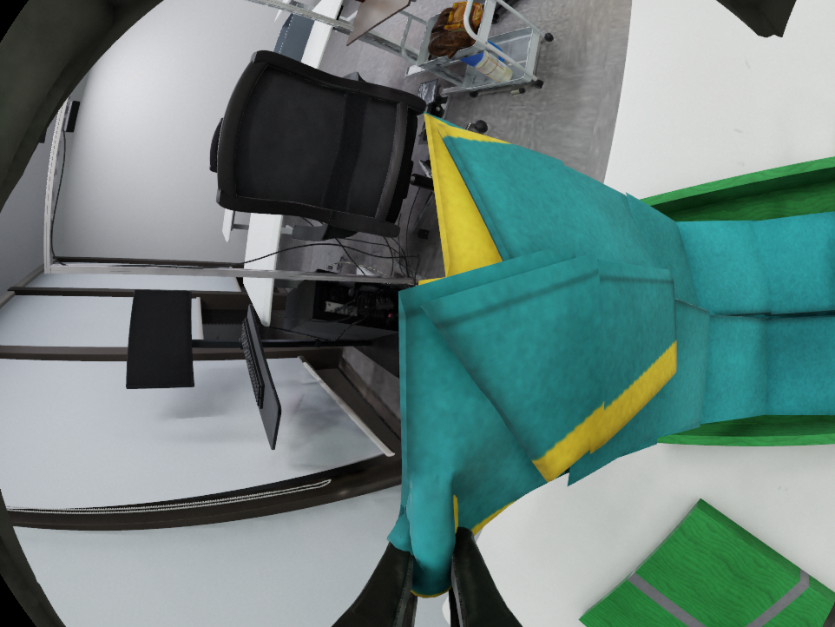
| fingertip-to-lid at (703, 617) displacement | Right 25.4 cm / down 25.6 cm / forward 2.8 cm. |
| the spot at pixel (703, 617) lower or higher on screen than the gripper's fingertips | Lower. |
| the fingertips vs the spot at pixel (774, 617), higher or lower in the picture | Higher. |
